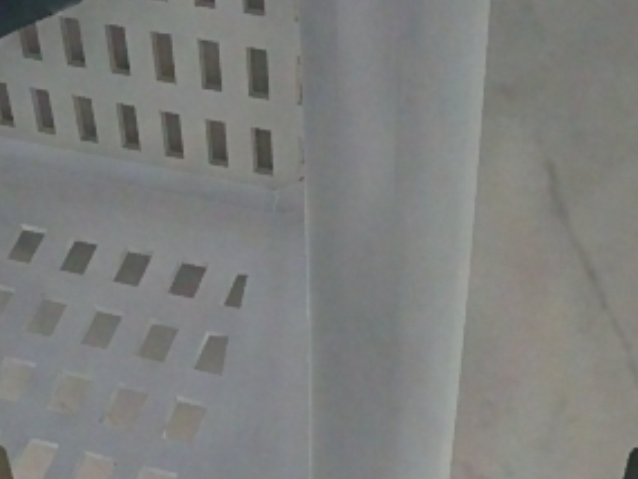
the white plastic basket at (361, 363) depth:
4.5 in
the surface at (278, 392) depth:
8.5 in
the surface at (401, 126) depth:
3.8 in
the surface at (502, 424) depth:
10.4 in
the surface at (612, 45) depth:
8.1 in
